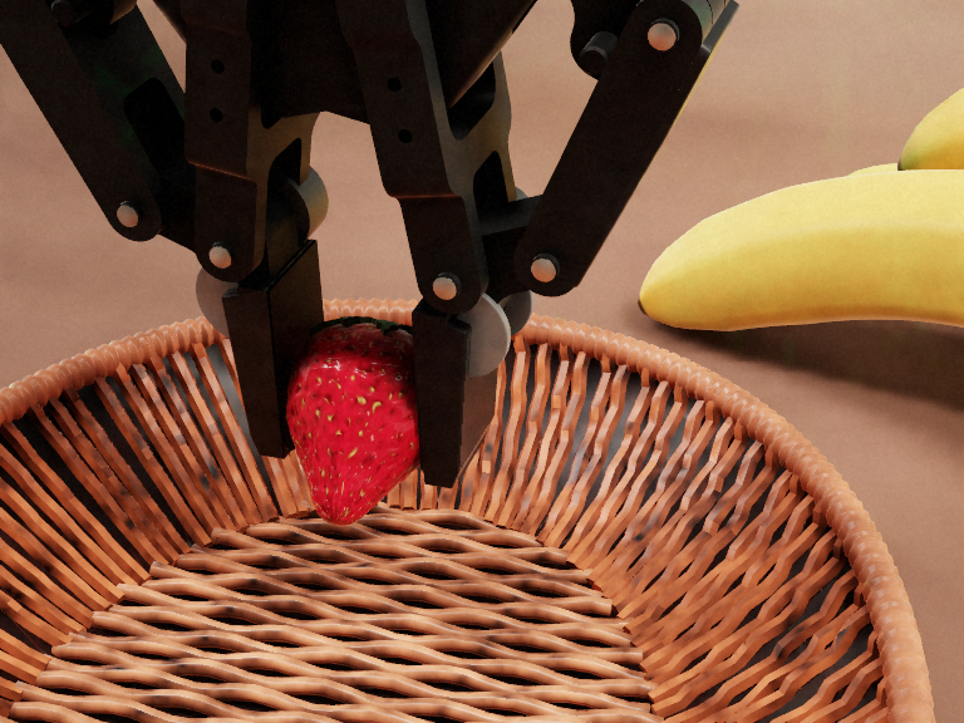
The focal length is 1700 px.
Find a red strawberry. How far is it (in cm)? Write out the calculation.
Position in the image: (358, 380)
Edge pixels: (346, 316), (358, 520)
Size in the image = √((358 - 346)² + (520 - 316)²) = 204 px
Real size ≈ 3.9 cm
Distance from the camera = focal length · real size / size in the image = 1700 · 3.9 / 204 = 32.5 cm
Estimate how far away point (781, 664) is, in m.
0.320
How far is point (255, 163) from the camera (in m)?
0.299
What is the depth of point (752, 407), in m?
0.362
